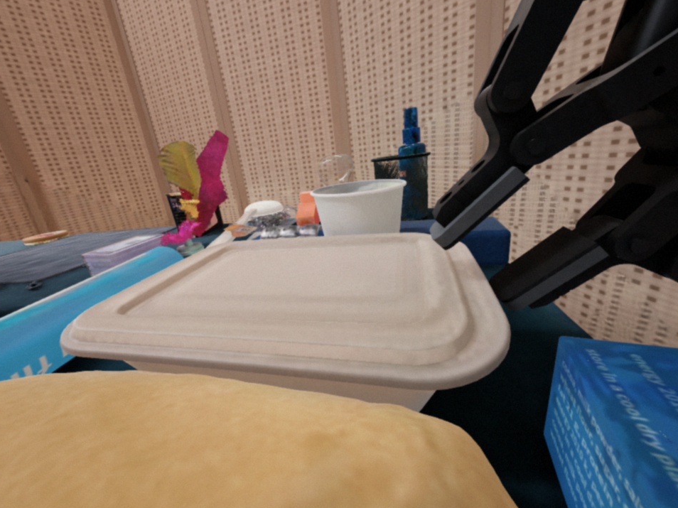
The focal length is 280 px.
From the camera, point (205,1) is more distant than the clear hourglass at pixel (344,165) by 22.7 inches.
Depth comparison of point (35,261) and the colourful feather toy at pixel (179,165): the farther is point (35,261).
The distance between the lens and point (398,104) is 31.8 inches.
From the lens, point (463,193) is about 4.2 inches away.
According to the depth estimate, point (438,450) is 2.1 inches from the camera.
